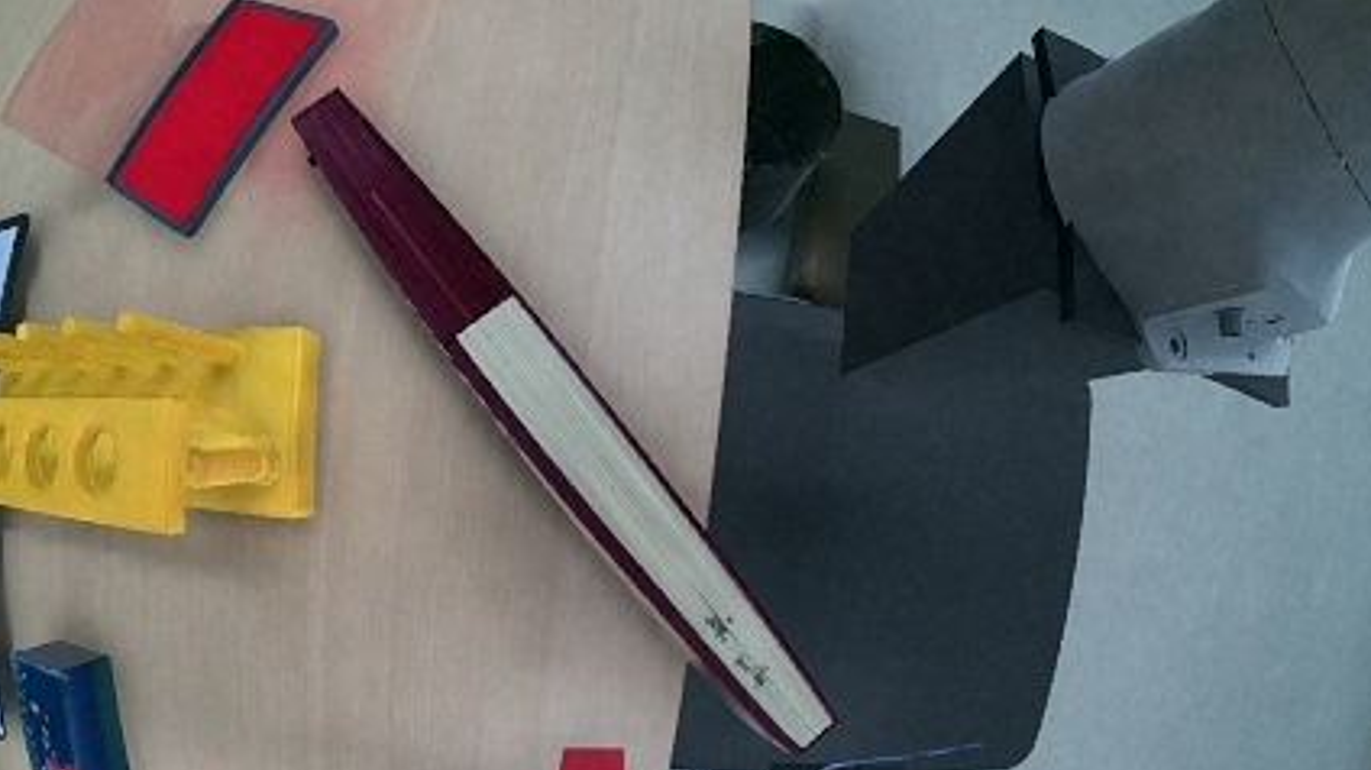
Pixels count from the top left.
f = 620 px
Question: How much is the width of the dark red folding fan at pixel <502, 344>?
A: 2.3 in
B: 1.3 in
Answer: B

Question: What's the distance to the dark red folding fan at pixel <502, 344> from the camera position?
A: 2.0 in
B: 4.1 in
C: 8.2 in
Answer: C

